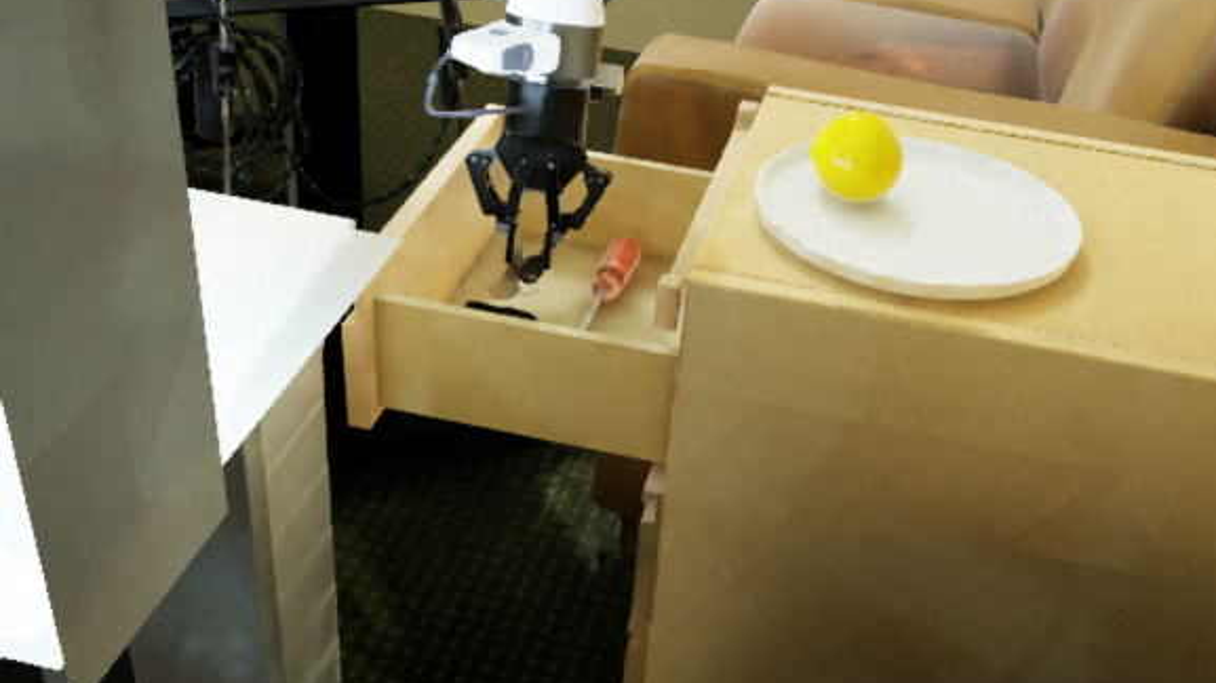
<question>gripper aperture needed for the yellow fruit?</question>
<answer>7.3 cm</answer>
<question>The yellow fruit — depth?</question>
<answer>110.3 cm</answer>
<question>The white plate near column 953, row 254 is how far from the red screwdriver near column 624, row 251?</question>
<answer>39.7 cm</answer>
